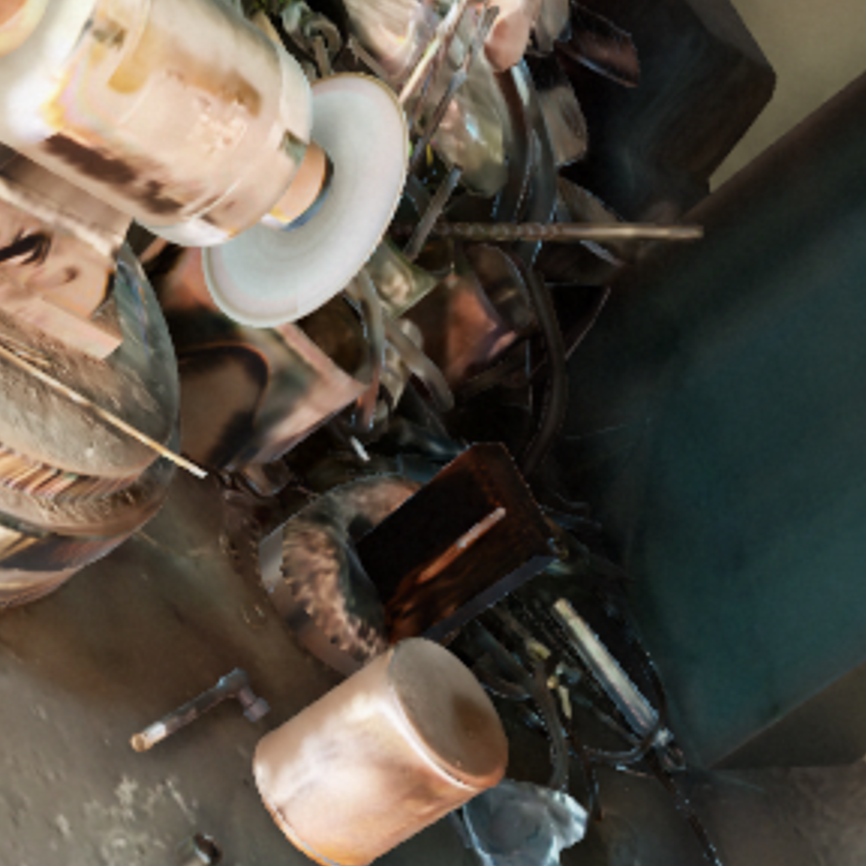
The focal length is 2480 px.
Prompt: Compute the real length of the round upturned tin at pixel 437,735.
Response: Approximately 0.18 metres

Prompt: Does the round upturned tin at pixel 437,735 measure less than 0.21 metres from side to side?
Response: Yes

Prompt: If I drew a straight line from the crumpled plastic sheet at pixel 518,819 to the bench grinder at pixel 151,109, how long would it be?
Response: Approximately 0.70 metres

